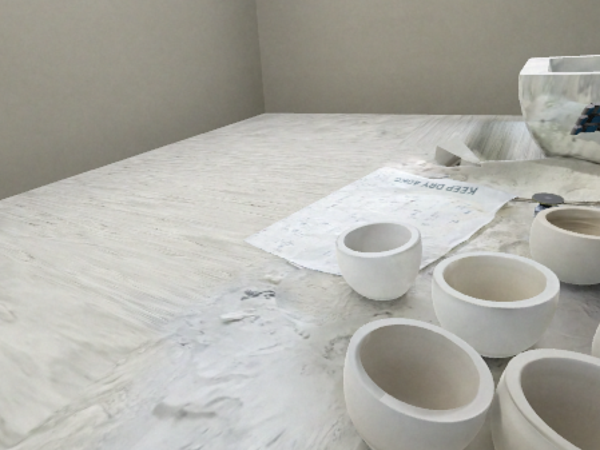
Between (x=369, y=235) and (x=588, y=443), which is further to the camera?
(x=369, y=235)

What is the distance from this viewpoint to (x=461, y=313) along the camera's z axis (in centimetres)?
74.1

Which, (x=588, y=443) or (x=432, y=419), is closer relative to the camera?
(x=432, y=419)

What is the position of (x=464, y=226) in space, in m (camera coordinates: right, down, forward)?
(0.602, 0.012, 1.367)

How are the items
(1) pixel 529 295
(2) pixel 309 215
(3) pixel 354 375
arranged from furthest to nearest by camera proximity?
(2) pixel 309 215 → (1) pixel 529 295 → (3) pixel 354 375

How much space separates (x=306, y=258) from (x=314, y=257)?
0.03m

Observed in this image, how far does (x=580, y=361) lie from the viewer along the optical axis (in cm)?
58.0

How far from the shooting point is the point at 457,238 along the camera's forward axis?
129.3 centimetres

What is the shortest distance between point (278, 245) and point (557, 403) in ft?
2.95

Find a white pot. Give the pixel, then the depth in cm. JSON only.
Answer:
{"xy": [434, 411], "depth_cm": 50.4}

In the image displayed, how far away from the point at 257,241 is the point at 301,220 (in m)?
0.23

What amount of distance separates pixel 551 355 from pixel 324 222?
3.161 ft

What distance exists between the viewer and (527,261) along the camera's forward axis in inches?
32.60

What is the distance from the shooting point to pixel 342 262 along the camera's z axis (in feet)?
3.17

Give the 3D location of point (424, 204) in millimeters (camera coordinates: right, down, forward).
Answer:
(529, -77, 1576)

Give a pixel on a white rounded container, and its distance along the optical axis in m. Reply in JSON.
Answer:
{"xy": [599, 234], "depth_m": 1.097}

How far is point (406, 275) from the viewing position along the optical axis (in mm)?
929

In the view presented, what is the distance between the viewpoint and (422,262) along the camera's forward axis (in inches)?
45.74

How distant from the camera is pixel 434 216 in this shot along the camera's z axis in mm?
1456
